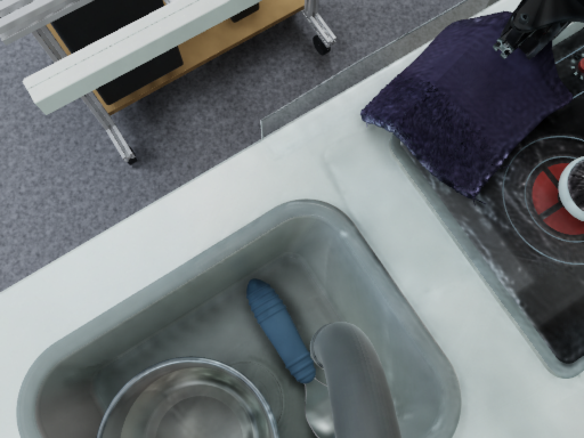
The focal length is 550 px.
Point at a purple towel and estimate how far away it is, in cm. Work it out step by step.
Pixel: (453, 92)
Edge pixels: (422, 52), (524, 138)
Span in the image = sqrt((524 - 422)^2 + (138 - 52)^2) = 133 px
Physical span: about 9.3 cm
Depth = focal length * physical span / span in the image = 550 * 9.3 / 133 = 38.5 cm
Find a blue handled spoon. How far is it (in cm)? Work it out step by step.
Pixel: (270, 324)
Edge pixels: (284, 363), (307, 350)
Span in the image = sqrt((307 - 284)^2 + (363 - 350)^2) = 26 px
Physical span: about 1.9 cm
Depth = focal length * physical span / span in the image = 550 * 1.9 / 26 = 40.2 cm
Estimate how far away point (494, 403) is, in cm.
34.2
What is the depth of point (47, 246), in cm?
101.2
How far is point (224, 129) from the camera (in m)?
1.08
